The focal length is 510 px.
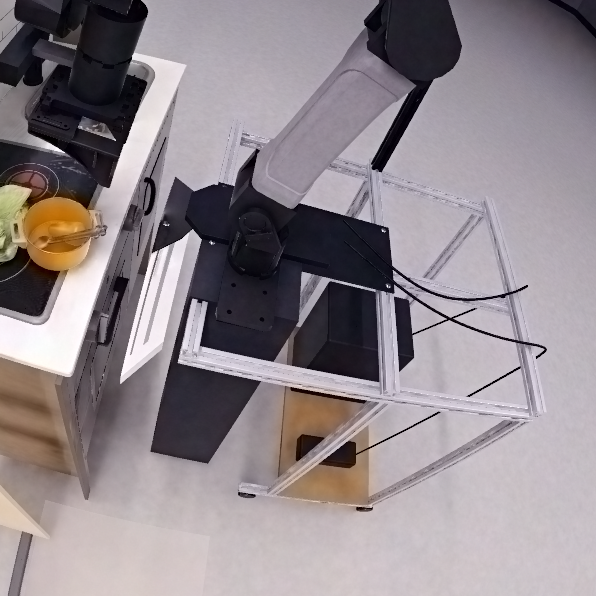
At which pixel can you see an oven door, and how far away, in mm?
[93, 395], 784 mm

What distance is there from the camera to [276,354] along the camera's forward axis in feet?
2.351

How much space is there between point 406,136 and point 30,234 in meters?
2.019

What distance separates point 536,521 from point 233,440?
950 millimetres

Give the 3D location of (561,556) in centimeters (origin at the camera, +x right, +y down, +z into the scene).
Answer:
(80.9, 80.6, 129.8)

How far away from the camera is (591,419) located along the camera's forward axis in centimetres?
164.6

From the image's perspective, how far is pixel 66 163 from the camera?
25.91 inches

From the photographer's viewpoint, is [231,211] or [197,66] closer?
[231,211]

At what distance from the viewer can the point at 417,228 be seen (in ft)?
6.258

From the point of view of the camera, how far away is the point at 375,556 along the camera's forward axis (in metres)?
1.163

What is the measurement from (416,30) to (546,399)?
1.598 meters

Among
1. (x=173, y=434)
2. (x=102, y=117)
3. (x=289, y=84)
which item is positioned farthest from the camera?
(x=289, y=84)

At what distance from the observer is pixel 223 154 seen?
5.899 ft

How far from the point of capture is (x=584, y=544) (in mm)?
1342

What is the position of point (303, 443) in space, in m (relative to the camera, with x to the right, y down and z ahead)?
(0.015, 0.336, 1.149)

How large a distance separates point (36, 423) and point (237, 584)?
23.25 inches

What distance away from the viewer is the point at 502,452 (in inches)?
57.19

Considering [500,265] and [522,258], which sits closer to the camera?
[500,265]
